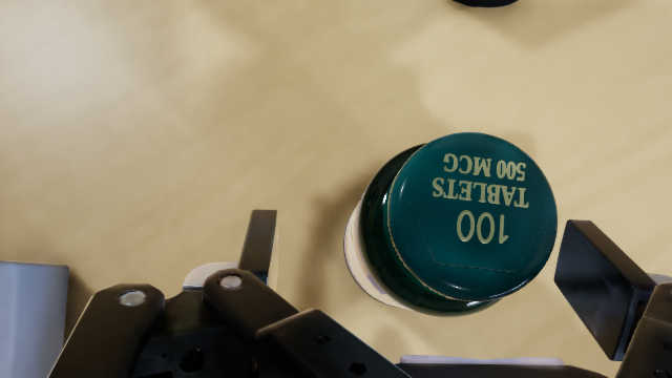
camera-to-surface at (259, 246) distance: 134 mm.
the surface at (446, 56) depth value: 249 mm.
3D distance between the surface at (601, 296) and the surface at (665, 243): 126 mm.
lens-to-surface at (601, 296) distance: 138 mm.
